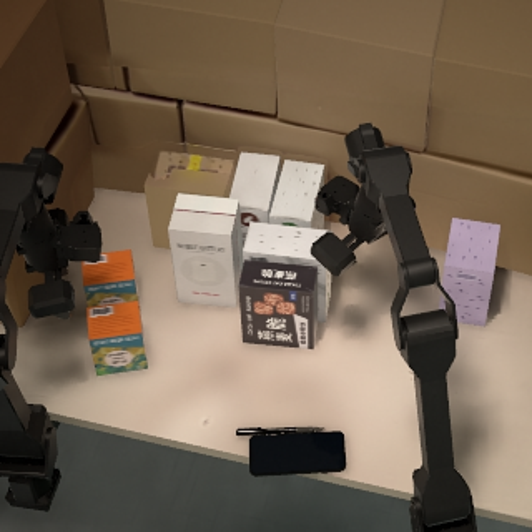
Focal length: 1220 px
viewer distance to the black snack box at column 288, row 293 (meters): 2.0
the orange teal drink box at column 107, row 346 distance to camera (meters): 1.9
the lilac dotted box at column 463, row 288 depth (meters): 2.1
